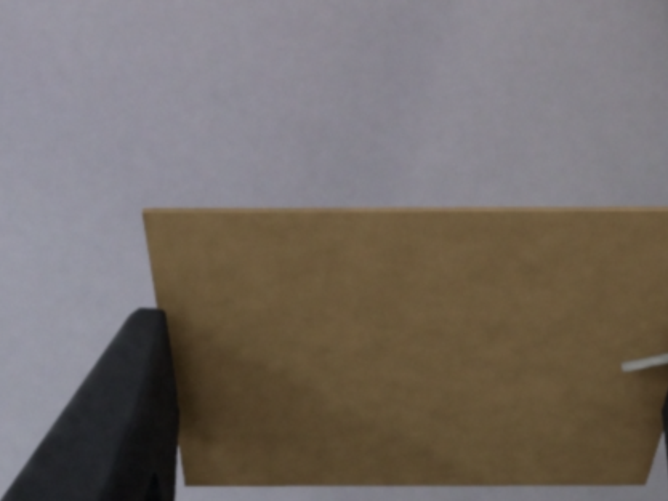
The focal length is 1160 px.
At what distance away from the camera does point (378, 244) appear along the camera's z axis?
0.100 meters

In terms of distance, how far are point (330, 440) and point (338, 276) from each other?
24 millimetres

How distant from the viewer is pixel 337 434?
11.9 centimetres

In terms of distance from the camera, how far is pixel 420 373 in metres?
0.112

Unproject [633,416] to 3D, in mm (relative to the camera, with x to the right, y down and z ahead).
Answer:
(30, 17, 117)

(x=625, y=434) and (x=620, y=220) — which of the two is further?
(x=625, y=434)

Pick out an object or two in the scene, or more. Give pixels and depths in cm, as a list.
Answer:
- brown paper tag [329, 397]: 11.5 cm

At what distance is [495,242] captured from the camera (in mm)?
100

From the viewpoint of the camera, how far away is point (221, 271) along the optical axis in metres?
0.103

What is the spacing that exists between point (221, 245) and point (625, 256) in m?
0.035

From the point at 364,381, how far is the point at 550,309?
20 mm

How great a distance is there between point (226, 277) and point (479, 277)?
2.3cm

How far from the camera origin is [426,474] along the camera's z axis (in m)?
0.124

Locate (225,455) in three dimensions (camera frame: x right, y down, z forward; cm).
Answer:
(-1.1, 2.2, 12.2)

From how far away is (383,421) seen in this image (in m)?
0.118

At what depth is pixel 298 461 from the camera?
0.122 meters
